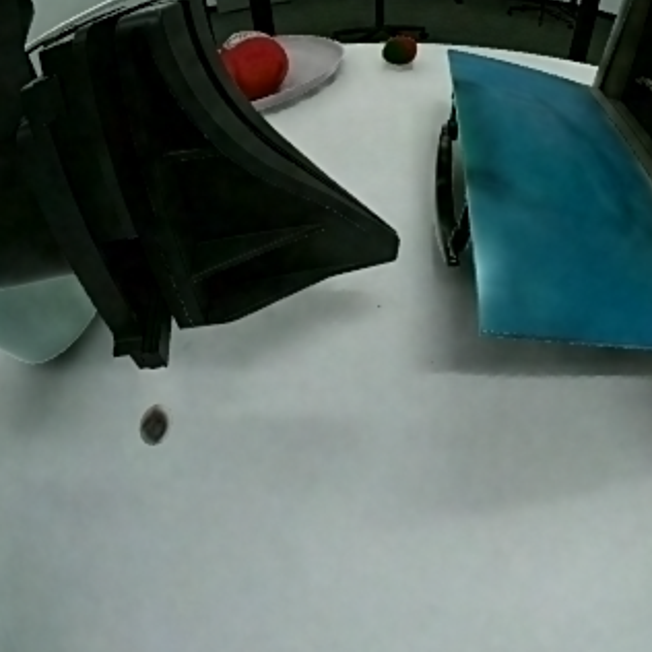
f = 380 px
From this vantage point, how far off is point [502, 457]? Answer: 0.155 m
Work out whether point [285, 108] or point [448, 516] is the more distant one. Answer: point [285, 108]
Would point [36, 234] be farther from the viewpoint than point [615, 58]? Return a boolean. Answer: false
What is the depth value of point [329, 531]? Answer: 0.154 m
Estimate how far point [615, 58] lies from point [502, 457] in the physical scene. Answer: 0.357 m
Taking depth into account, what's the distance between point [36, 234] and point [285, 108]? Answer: 0.342 m
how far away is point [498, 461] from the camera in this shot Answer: 0.155 m
